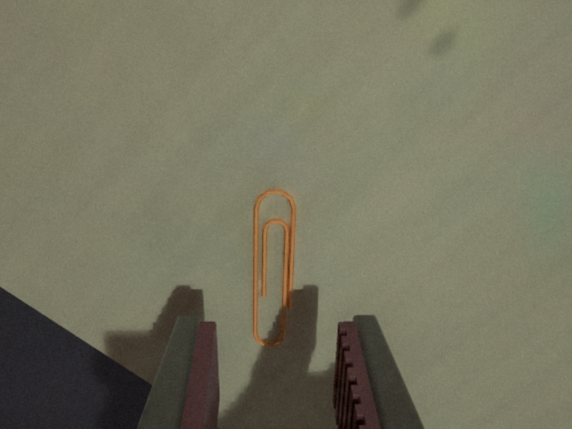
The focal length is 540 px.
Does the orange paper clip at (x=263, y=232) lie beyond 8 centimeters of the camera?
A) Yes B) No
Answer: A) Yes
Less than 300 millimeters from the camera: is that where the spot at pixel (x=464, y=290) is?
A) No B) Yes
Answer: B) Yes
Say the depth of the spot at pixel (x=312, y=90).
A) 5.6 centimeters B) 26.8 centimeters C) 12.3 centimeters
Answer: C) 12.3 centimeters
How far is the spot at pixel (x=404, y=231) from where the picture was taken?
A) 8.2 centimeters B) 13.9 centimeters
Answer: B) 13.9 centimeters
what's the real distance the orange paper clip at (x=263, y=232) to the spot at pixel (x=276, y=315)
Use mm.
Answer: 27 millimeters.
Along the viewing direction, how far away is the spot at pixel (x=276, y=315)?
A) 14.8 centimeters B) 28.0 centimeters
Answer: A) 14.8 centimeters
